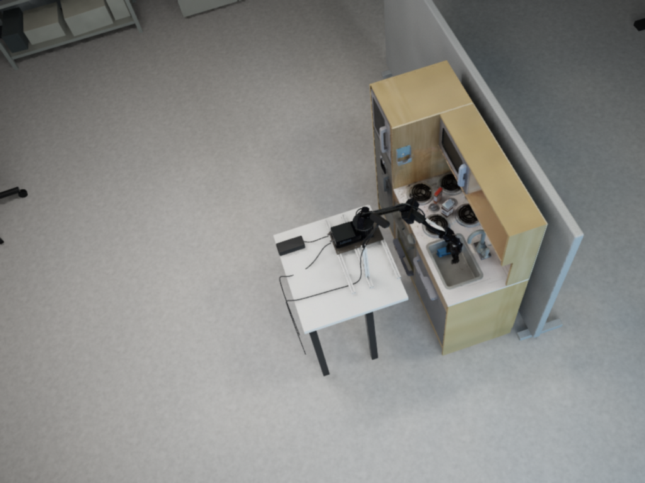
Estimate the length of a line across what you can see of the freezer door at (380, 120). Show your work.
Real size ≈ 32.1 cm
Opposite edges: (371, 90), (391, 156)
Size in the image = √((391 − 371)² + (156 − 90)²) = 69 px
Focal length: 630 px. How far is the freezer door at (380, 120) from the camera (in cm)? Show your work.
Distance from the camera = focal length × real size / size in the image = 630 × 32.1 / 69 = 293.1 cm
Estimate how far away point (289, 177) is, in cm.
406.0
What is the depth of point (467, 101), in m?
2.828
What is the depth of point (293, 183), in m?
4.030
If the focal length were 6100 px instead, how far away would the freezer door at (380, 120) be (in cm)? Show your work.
Distance from the camera = focal length × real size / size in the image = 6100 × 32.1 / 69 = 2837.8 cm
